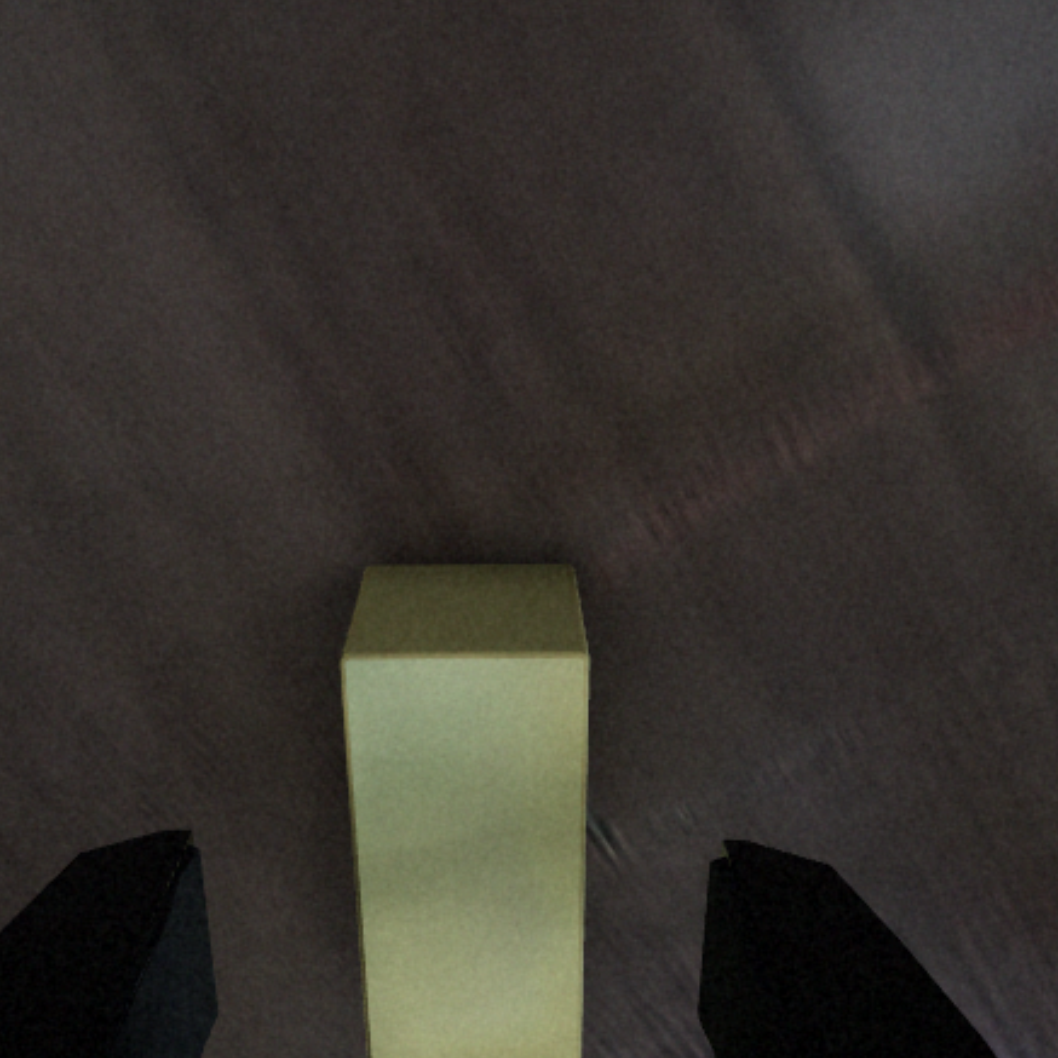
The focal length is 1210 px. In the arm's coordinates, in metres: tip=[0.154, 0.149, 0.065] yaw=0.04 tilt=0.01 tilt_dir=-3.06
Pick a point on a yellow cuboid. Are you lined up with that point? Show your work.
Yellow cuboid: pixel (439, 860)
Going straight down, the gripper lands at: (463, 813)
Gap right in the picture: about -0.003 m
Gap up in the picture: about -0.007 m
Picture right, in the arm's axes = (cos(yaw), sin(yaw)) = (cos(0.04), sin(0.04)) = (0.999, 0.040)
Picture up, in the arm's axes = (-sin(yaw), cos(yaw)) = (-0.040, 0.999)
Move = gap right * picture right + gap up * picture up = -0.003 * (0.999, 0.040) + (-0.007) * (-0.040, 0.999) = (-0.003, -0.007) m
Goal = tip + move = (0.154, 0.149) + (-0.003, -0.007) = (0.151, 0.142) m
Length of the move = sqrt((-0.003)^2 + (-0.007)^2) = 0.008 m
Lined up (within 0.02 m)? 0.008 < 0.02, so yes
